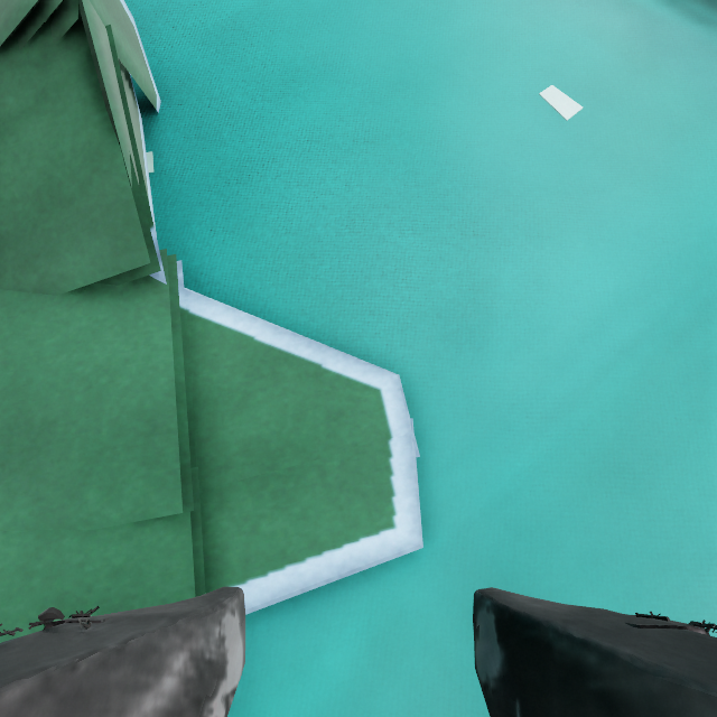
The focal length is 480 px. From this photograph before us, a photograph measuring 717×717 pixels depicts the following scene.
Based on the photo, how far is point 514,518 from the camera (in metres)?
0.15

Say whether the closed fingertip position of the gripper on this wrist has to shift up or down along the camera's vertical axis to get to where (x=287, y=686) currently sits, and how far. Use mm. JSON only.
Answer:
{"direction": "down", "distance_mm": 51}

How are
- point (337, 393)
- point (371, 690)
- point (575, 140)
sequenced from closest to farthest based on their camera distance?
point (371, 690)
point (337, 393)
point (575, 140)

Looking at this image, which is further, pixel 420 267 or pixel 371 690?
pixel 420 267

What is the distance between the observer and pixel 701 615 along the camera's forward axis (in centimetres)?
14.0

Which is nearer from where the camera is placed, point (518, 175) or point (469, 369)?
point (469, 369)

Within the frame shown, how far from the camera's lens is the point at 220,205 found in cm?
19.8

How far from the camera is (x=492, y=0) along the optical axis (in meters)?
0.25

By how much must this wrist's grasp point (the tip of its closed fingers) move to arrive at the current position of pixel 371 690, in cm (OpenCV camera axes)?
(0.3, 5.2, 5.9)

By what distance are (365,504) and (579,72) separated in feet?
0.73

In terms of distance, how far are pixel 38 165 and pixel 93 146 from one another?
2.1 cm

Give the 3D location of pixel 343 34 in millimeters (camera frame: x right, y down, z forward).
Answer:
(-7, -160, 240)

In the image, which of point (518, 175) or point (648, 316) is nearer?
point (648, 316)

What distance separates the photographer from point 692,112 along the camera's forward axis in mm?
219

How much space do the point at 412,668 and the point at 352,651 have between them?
17 mm

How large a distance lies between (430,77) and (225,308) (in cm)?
15.1

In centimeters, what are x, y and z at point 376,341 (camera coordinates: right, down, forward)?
(0.7, -0.6, 17.4)

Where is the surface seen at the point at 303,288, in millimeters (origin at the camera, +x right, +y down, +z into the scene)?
(-21, -26, 182)

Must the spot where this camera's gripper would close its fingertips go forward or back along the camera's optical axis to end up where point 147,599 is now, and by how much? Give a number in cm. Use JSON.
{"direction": "forward", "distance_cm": 5.6}

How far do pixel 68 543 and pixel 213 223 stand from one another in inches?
4.85

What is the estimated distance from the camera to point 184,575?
0.434 feet

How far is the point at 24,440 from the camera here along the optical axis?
143 mm

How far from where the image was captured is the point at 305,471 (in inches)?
5.95

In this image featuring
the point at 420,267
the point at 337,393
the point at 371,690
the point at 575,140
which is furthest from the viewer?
the point at 575,140

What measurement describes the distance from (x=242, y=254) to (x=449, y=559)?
0.13 meters

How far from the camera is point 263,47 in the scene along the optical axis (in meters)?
0.24

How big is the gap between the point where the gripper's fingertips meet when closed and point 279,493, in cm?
7.9
